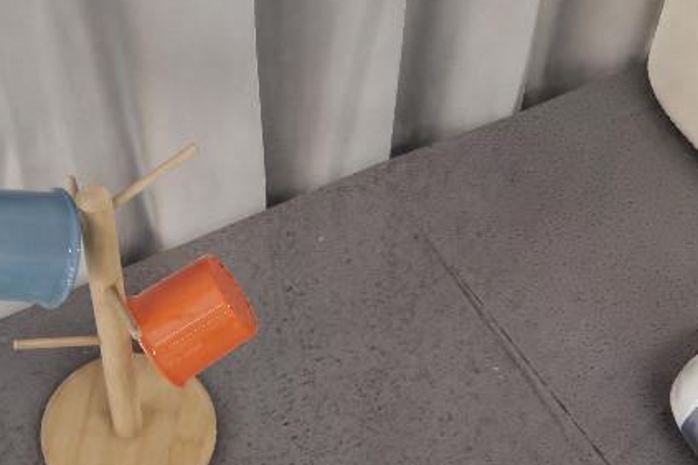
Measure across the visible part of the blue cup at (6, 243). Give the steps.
Physical size: about 6.7 cm
Opposite edges: (6, 188), (6, 301)
Apparent size = 301 - 188 = 113 px
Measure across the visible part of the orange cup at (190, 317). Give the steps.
Physical size: about 6.6 cm
Opposite edges: (165, 278), (218, 359)
Apparent size = sqrt((218 - 165)^2 + (359 - 278)^2) = 97 px
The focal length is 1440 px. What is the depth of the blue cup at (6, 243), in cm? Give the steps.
Distance = focal length * physical size / apparent size = 1440 * 6.7 / 113 = 85.4 cm
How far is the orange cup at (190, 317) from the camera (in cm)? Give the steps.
Distance = focal length * physical size / apparent size = 1440 * 6.6 / 97 = 98.0 cm
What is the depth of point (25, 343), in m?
0.943
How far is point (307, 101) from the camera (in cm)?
115.3
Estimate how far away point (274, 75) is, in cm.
113.7
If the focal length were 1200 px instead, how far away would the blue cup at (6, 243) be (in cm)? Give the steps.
Distance = focal length * physical size / apparent size = 1200 * 6.7 / 113 = 71.2 cm
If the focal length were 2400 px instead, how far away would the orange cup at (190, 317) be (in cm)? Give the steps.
Distance = focal length * physical size / apparent size = 2400 * 6.6 / 97 = 163.3 cm
